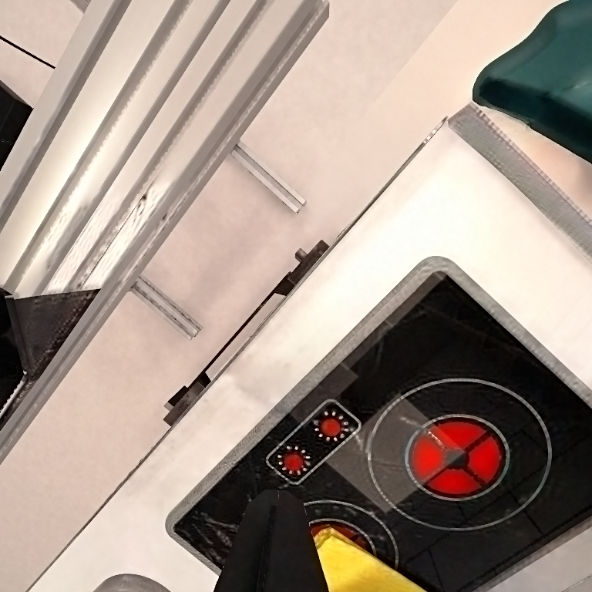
distance from fingertips to the point at <556, 232>? Answer: Around 18.6 cm.
Tool tip moves 12 cm along its heading. Still short of the point at <378, 298> afterwards? (Y/N) Answer: N.
Measure how far the point at <441, 275> is from the gripper's fingertips. Answer: Around 13.2 cm.
